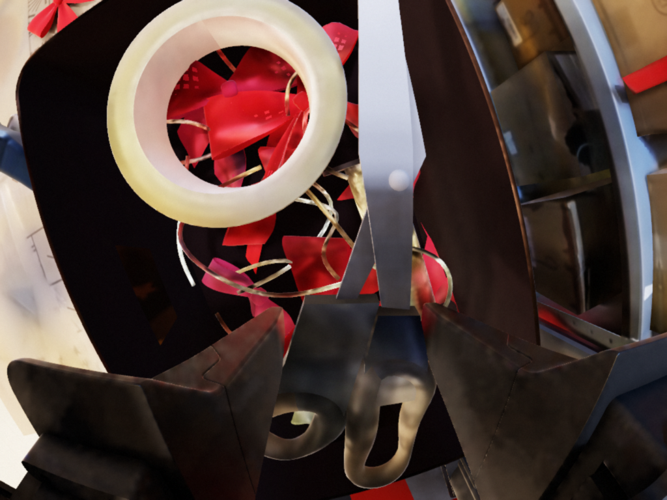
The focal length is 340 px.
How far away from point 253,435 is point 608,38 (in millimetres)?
502

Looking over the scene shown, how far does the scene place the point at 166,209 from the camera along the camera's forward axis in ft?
0.429

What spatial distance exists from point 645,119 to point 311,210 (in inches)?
15.74

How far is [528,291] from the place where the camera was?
0.425ft

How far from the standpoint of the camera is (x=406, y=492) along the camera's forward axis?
1.432 feet

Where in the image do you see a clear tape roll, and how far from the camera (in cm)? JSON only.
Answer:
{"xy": [211, 27], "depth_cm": 12.3}

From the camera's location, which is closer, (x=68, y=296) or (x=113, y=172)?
(x=113, y=172)

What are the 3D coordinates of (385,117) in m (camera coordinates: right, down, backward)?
(0.014, -0.035, -0.084)

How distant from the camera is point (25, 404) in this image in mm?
33

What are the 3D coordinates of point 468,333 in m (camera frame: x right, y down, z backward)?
(0.033, 0.020, -0.077)

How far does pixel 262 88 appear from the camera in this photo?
17.6 cm

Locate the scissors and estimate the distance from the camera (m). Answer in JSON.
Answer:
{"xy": [331, 366], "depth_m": 0.102}

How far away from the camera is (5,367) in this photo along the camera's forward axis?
0.245 m

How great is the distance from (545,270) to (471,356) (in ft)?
1.988

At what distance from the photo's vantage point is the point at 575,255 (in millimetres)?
449

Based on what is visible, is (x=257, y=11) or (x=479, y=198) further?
(x=479, y=198)

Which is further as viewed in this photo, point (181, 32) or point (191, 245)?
point (191, 245)

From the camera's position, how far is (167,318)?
0.606 feet

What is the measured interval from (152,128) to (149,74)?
2.8 cm
